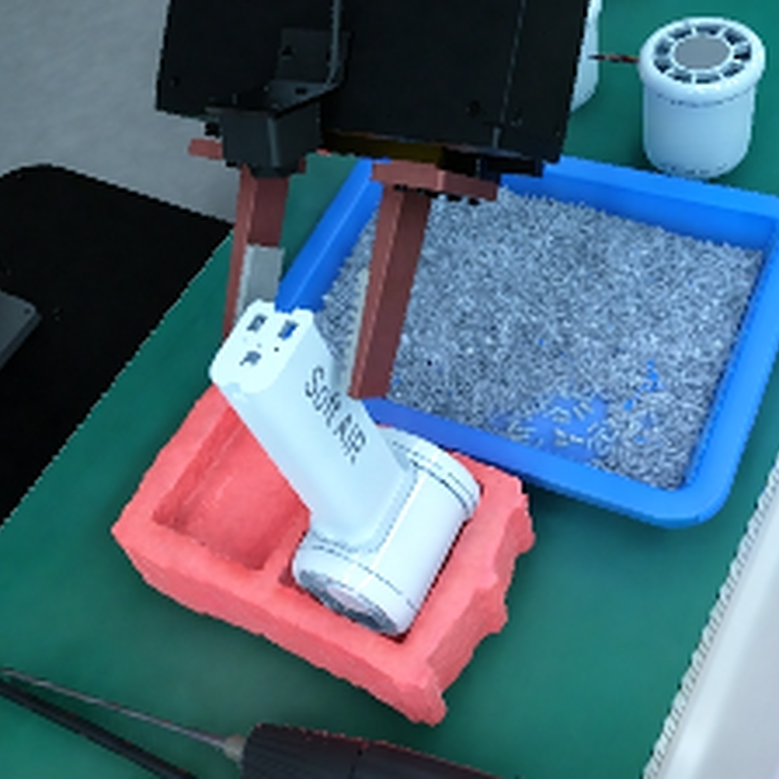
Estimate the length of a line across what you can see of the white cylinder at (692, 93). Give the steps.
Physical span ≈ 7.8 cm
Endpoints: (666, 28), (724, 173)
Span in pixels = √((724 − 666)² + (173 − 28)²) = 156 px
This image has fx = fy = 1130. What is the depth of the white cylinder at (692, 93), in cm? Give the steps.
Distance from the camera = focal length × physical span ÷ span in pixels = 1130 × 7.8 ÷ 156 = 56.5 cm
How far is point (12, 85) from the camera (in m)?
2.08
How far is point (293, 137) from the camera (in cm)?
34.4
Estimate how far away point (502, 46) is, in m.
0.32
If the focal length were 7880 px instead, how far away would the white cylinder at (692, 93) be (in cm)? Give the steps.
Distance from the camera = focal length × physical span ÷ span in pixels = 7880 × 7.8 ÷ 156 = 394.0 cm
